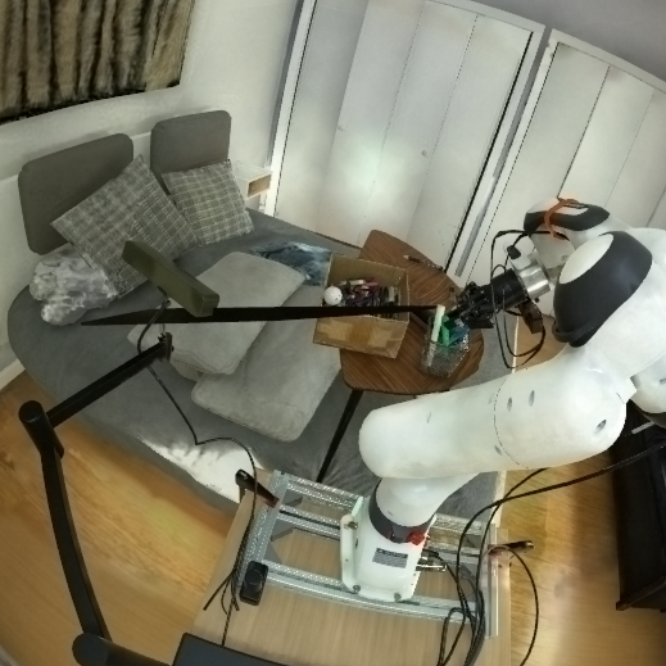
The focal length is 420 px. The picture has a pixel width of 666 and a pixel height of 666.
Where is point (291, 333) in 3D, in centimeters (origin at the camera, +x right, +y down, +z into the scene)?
(-14.3, 0.0, 145.6)

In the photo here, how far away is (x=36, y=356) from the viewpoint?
1.383 m

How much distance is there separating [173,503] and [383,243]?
1290 millimetres

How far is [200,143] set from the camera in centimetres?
214.5

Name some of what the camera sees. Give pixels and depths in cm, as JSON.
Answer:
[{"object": "mesh container", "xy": [438, 370], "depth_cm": 95.8}, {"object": "cushion", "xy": [203, 199], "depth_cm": 201.6}]

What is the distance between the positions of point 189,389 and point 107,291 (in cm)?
56.0

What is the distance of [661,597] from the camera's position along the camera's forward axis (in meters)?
1.151

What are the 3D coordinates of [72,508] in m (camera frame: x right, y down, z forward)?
(-1.070, 0.705, 1.380)

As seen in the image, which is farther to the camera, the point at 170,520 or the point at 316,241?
the point at 316,241

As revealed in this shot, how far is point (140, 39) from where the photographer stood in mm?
1573

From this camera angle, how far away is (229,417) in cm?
121.4

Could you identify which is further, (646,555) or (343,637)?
(646,555)

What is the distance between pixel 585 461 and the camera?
2005 millimetres

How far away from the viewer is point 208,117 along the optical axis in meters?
2.099

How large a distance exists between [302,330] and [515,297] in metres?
0.845

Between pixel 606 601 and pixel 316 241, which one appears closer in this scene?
pixel 606 601

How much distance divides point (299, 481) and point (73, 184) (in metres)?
1.544

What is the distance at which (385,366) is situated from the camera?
3.098ft
